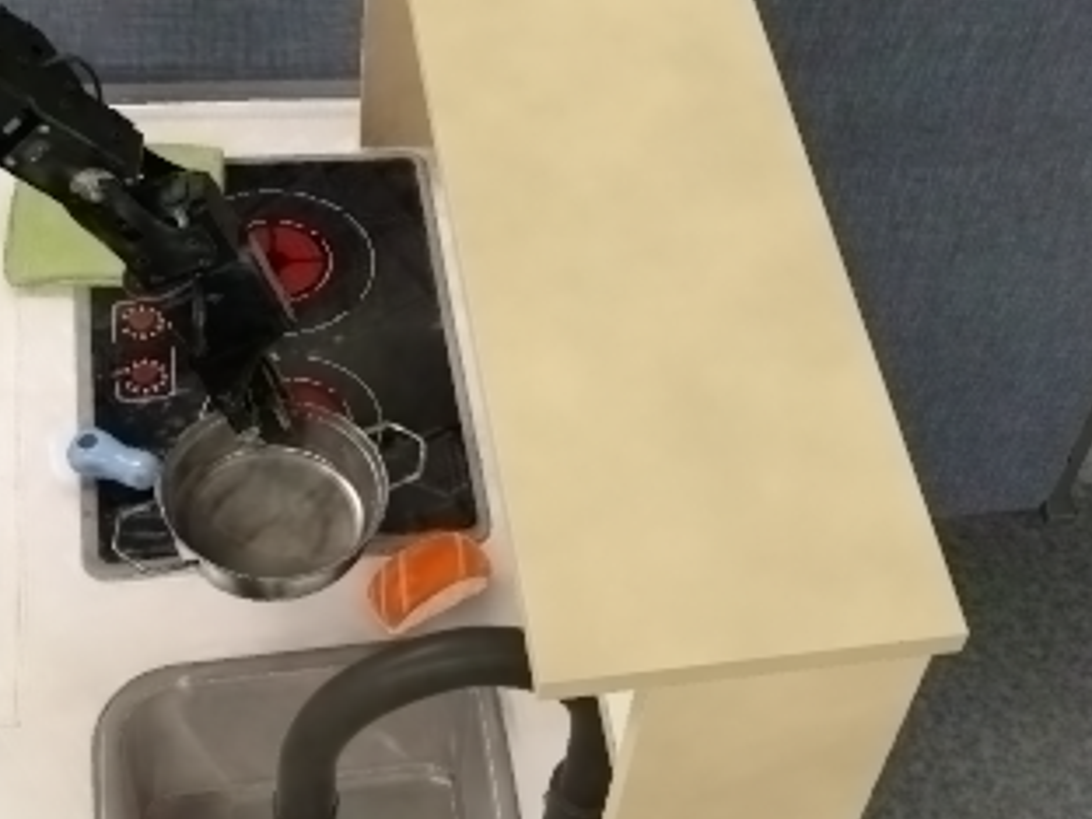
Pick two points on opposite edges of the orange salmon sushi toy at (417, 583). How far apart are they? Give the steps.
Real size: about 5.9 cm
Edges: (371, 607), (482, 551)
Apparent size = sqrt((482 - 371)^2 + (607 - 551)^2) = 124 px
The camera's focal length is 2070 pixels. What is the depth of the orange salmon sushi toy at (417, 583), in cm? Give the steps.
Distance = focal length * real size / apparent size = 2070 * 5.9 / 124 = 98.5 cm
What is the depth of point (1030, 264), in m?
1.657
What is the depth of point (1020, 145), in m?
1.544
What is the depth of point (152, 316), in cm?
109.1
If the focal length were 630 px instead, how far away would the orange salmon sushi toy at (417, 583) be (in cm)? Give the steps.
Distance = focal length * real size / apparent size = 630 * 5.9 / 124 = 30.0 cm
